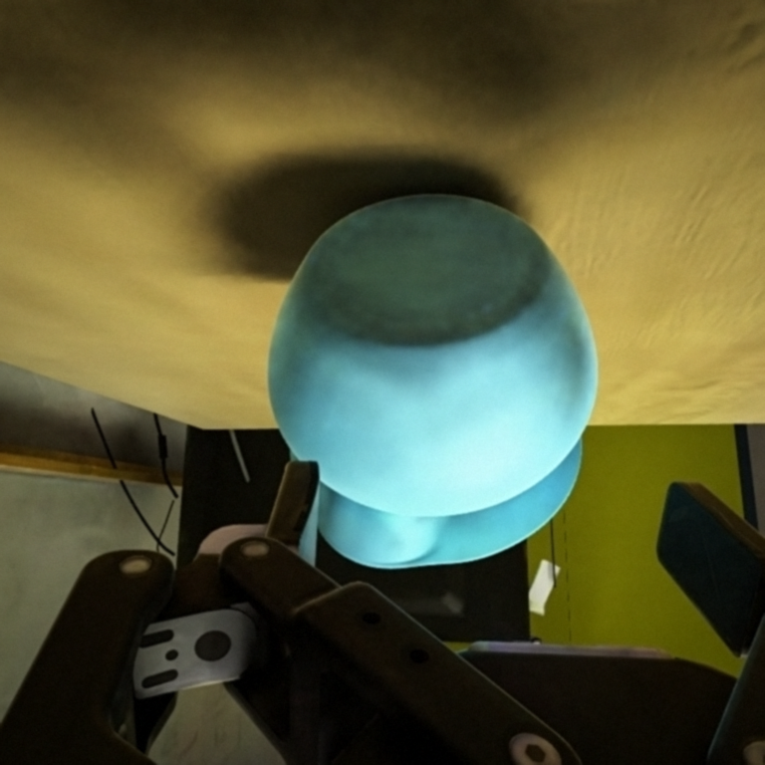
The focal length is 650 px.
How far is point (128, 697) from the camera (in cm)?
8.6
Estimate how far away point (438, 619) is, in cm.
83.3
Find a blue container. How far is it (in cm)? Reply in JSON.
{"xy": [421, 422], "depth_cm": 15.7}
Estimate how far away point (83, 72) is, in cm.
14.5
